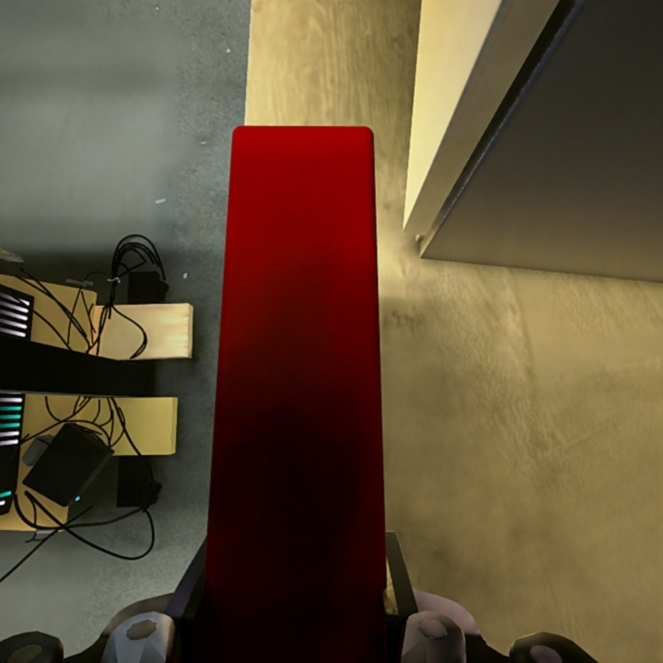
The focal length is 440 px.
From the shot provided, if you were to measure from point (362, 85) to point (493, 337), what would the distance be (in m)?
0.222

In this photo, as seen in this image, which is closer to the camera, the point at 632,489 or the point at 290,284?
the point at 290,284

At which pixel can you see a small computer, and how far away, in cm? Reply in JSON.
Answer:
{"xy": [55, 470], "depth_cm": 99.4}

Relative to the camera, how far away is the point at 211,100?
4.370 feet

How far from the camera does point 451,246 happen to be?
0.298 meters

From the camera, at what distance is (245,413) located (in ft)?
0.356

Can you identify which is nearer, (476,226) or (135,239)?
(476,226)

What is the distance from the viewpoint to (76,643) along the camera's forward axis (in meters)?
1.086

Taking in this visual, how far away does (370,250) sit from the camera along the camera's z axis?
4.71 inches

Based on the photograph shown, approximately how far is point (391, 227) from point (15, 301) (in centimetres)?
105.2

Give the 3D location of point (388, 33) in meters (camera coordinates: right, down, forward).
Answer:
(0.047, -0.243, 0.361)

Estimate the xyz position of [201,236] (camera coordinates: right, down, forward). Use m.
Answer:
(-0.369, -0.271, 1.261)

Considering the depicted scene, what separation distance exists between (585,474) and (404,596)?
0.263 meters

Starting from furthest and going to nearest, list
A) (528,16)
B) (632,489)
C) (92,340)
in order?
1. (92,340)
2. (632,489)
3. (528,16)

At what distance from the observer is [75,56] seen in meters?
1.355

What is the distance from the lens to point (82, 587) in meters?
1.107

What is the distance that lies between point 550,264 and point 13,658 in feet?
1.085

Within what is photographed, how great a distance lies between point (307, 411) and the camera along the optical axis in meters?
0.109
